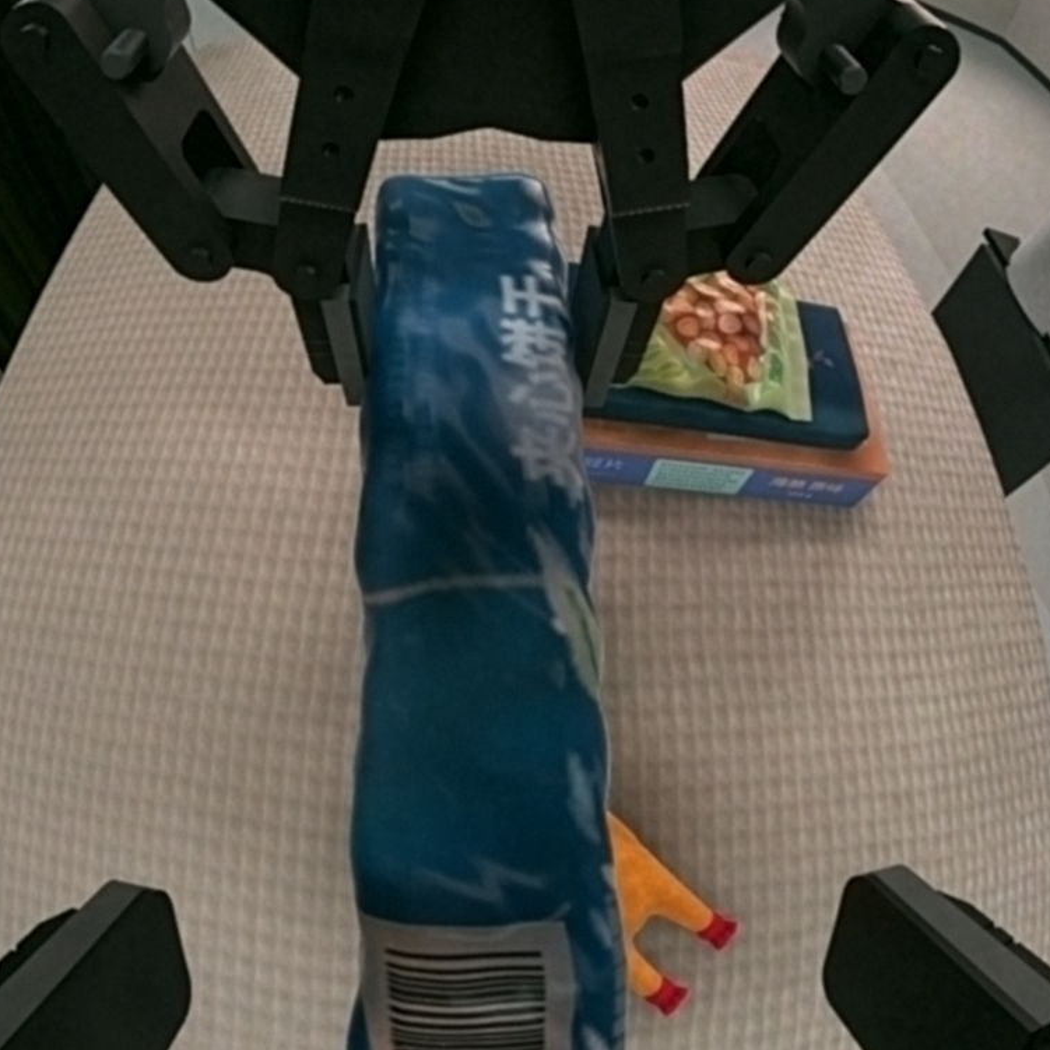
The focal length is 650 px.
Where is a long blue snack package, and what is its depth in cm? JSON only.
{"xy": [537, 1039], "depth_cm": 7.3}
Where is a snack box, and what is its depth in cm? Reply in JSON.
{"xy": [663, 462], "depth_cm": 27.2}
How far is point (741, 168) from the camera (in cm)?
10.4
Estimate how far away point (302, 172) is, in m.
0.079
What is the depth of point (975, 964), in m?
0.038
